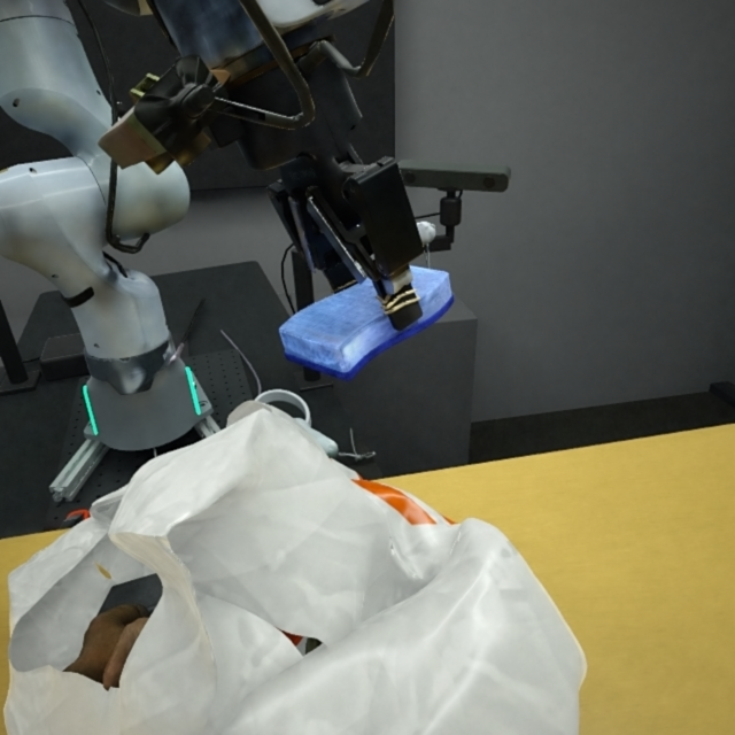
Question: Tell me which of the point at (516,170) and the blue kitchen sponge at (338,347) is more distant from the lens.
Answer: the point at (516,170)

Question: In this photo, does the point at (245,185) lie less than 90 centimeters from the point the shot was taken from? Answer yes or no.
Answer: no

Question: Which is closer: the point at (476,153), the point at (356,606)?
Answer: the point at (356,606)

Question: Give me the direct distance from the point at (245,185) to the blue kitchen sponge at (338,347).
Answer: 174.0 centimeters

